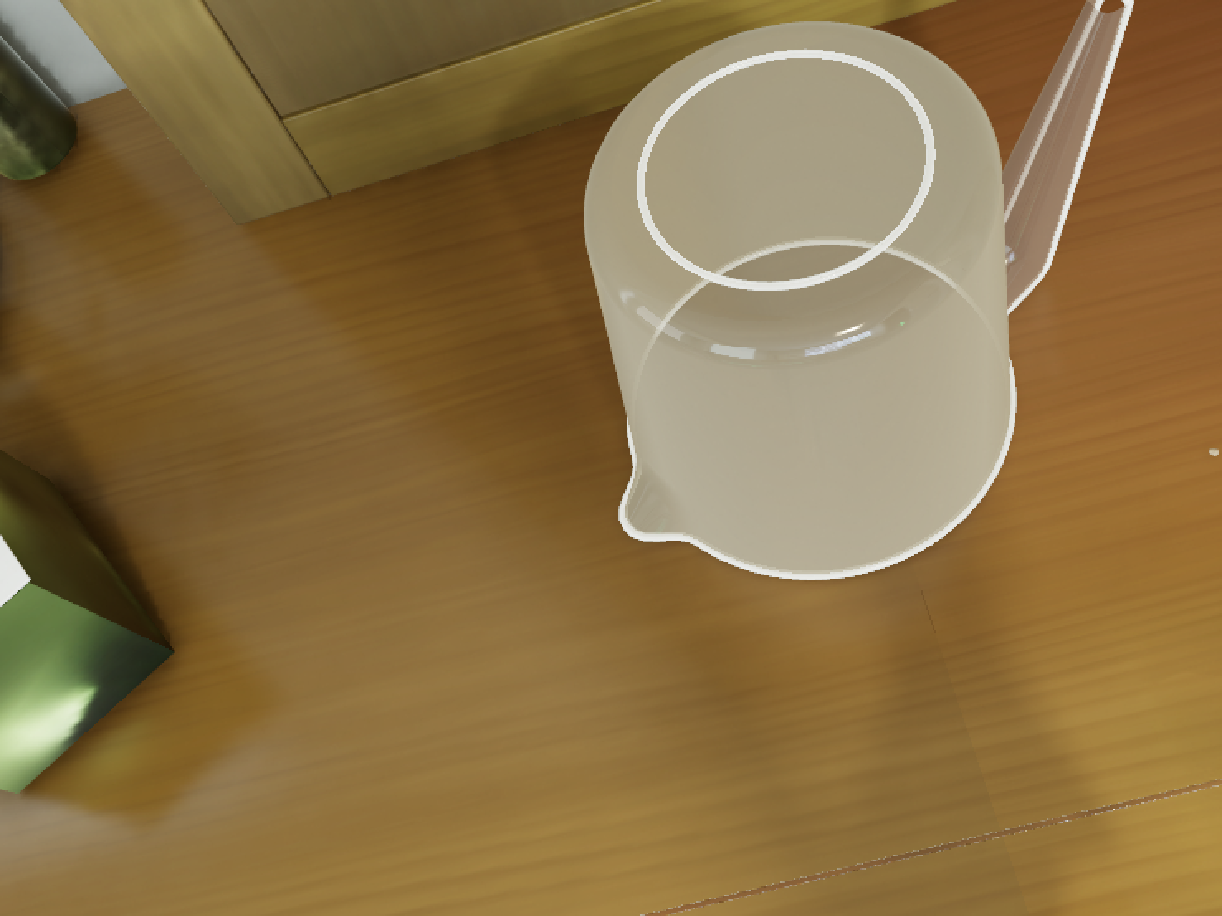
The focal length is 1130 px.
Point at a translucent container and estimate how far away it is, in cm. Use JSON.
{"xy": [854, 372], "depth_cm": 27.1}
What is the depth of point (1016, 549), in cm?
35.4
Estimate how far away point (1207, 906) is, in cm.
30.5
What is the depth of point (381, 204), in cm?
46.7
